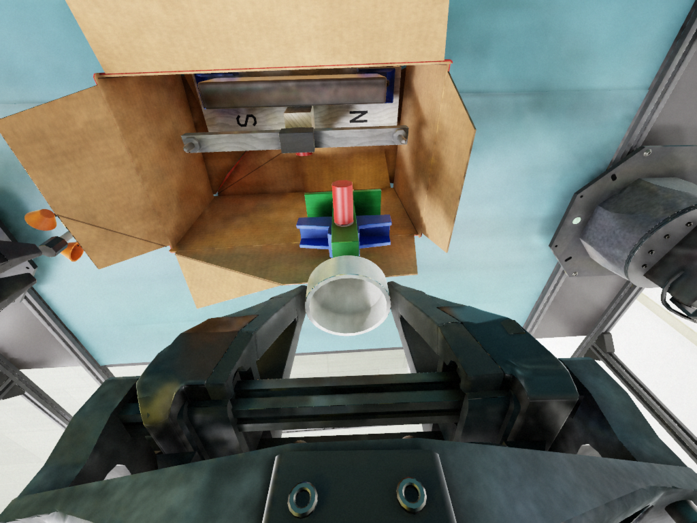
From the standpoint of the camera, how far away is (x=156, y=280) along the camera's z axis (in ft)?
1.479

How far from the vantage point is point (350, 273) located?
0.139 meters

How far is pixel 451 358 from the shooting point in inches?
3.26

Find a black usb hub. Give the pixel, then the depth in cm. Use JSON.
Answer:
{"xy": [211, 93], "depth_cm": 24.4}

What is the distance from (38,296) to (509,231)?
75.3cm

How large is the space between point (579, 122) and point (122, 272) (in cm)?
67.1

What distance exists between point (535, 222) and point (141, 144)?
0.502 meters

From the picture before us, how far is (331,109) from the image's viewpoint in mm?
302

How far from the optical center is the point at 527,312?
21.91 inches

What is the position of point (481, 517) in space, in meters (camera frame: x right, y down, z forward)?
(0.021, 0.041, 0.046)

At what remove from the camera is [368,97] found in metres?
0.254

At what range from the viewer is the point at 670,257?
34.4cm

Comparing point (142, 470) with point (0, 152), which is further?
point (0, 152)

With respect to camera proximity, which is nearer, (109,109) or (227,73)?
(109,109)

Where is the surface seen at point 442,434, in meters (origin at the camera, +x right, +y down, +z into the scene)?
(0.032, 0.059, 0.097)

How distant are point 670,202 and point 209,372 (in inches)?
19.46

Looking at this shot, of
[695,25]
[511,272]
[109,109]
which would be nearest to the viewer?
[109,109]

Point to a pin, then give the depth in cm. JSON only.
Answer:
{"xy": [343, 195], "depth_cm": 17.9}

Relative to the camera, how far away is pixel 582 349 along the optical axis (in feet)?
2.113
